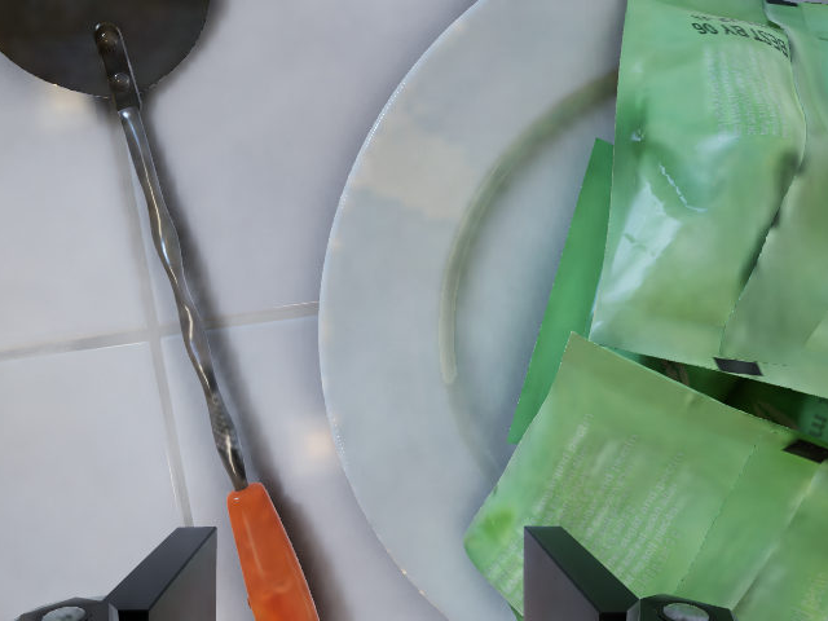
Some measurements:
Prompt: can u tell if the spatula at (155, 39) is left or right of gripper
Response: Left

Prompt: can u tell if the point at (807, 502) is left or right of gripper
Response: Right

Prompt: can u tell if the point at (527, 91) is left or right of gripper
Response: Right

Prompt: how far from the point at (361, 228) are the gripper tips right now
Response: 8.4 cm

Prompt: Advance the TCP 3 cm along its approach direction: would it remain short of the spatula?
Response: Yes

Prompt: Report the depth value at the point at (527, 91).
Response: 16.8 cm

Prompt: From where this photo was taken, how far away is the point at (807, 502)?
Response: 13.5 cm

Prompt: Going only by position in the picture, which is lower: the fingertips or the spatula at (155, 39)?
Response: The fingertips

